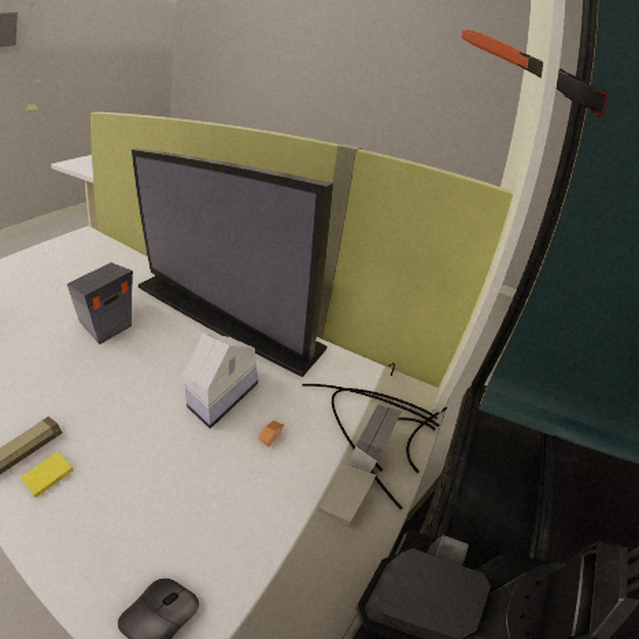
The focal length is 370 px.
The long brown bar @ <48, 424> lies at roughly 17.0 inches from the camera.
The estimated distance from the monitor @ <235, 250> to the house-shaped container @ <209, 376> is 9.2 inches.
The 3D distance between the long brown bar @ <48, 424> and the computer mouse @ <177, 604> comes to 12.7 inches.
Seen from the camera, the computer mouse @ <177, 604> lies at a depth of 11.8 inches.
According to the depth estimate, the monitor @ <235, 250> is 24.0 inches from the camera.
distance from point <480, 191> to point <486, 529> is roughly 20.0 inches
